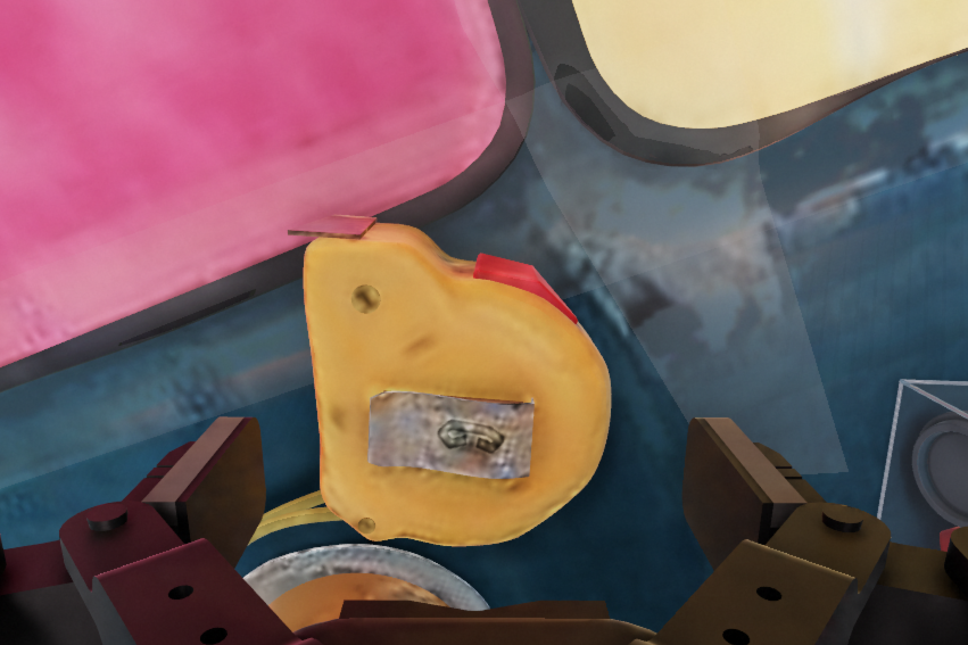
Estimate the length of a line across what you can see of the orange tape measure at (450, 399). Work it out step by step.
True span ≈ 6.4 cm
Opposite edges: (314, 382), (609, 419)
Span in the image = √((609 - 314)² + (419 - 382)²) = 297 px
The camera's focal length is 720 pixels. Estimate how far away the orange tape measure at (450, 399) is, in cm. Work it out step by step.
Depth = focal length · true span / span in the image = 720 · 6.4 / 297 = 15.5 cm
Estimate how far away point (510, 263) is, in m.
0.162
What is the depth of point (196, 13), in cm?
15.8
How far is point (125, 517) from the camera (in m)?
0.098
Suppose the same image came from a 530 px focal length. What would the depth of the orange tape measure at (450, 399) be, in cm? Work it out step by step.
Depth = focal length · true span / span in the image = 530 · 6.4 / 297 = 11.4 cm
